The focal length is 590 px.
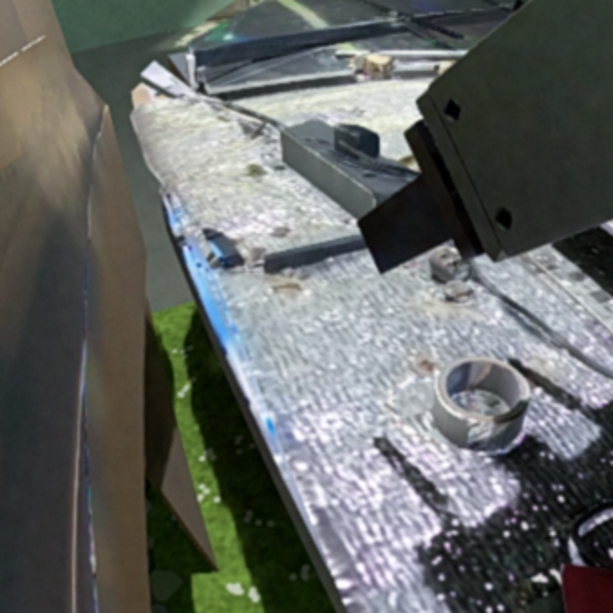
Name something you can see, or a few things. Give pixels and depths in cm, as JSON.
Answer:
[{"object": "grey ring", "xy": [476, 425], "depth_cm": 26.0}]

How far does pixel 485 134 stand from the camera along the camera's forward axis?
0.117 m

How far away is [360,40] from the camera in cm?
84.0

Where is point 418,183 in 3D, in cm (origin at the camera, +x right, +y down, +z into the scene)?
(3.5, -3.9, 18.0)

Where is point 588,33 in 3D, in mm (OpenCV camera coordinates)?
(48, -49, 87)

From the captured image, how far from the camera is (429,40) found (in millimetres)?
848

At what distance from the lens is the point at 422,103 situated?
130 mm

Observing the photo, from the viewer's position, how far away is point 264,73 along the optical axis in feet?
2.544

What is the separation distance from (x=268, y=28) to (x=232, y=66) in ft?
0.446

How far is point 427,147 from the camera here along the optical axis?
142mm

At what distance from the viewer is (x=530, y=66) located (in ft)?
0.329

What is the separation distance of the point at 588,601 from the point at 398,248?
5.97 inches

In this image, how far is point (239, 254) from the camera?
0.416 metres

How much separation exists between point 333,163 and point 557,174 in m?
0.373
